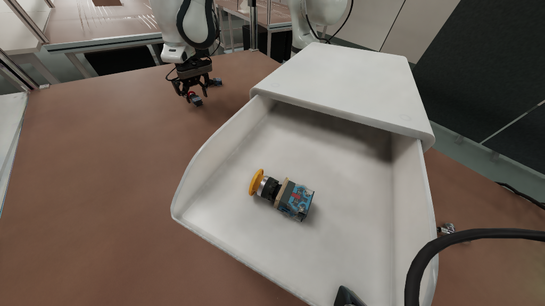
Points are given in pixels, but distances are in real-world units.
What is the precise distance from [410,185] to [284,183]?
153 mm

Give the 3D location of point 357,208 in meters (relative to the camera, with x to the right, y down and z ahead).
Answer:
(0.116, 0.075, 0.217)

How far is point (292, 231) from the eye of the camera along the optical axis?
7.71 inches

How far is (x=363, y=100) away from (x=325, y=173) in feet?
0.439

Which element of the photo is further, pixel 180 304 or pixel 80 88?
pixel 80 88

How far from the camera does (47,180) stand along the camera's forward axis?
45.0 cm

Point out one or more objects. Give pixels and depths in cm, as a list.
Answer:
- yellow button (296, 206): 18.6 cm

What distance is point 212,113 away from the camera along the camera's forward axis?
0.693 metres

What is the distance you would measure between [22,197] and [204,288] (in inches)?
21.36

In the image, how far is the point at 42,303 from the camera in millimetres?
296

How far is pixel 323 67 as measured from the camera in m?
0.351

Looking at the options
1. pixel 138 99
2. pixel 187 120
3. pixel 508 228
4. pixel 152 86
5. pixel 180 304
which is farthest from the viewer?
pixel 152 86

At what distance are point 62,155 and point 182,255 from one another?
534 millimetres

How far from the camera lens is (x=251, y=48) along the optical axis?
1.222m

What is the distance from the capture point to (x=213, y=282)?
331mm

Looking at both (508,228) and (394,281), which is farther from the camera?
(394,281)

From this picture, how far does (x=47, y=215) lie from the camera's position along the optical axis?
1.285 feet

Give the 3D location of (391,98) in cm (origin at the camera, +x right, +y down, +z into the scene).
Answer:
(19.9, -9.1, 26.7)
